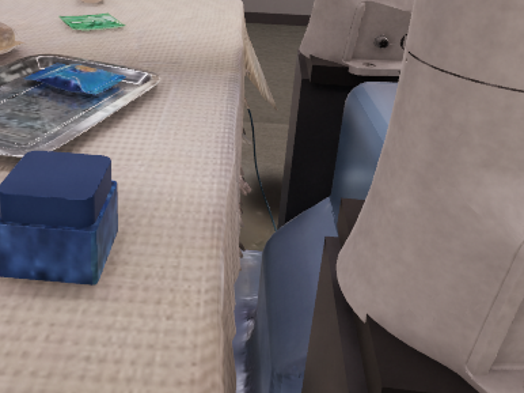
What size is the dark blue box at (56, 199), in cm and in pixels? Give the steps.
Physical span ~ 8.2 cm
Endpoints: (50, 281), (61, 152)
Apparent span = sqrt((61 - 50)**2 + (281 - 152)**2) = 129 px
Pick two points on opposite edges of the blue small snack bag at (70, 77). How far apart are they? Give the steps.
Physical span ~ 10.3 cm
Endpoints: (32, 74), (119, 81)
Apparent span = sqrt((119 - 32)**2 + (81 - 74)**2) = 87 px
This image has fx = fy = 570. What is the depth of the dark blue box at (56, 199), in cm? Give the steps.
Distance = focal length * physical span / apparent span = 570 * 8.2 / 129 = 36.2 cm
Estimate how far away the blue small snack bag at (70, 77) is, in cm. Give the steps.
Distance = focal length * physical span / apparent span = 570 * 10.3 / 87 = 67.5 cm
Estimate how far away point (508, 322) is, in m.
0.253
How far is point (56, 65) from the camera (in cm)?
70.2
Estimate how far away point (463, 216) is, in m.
0.260
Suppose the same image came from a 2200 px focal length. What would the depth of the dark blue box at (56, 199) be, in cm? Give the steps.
Distance = focal length * physical span / apparent span = 2200 * 8.2 / 129 = 139.8 cm
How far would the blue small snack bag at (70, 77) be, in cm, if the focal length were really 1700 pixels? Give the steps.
Distance = focal length * physical span / apparent span = 1700 * 10.3 / 87 = 201.3 cm
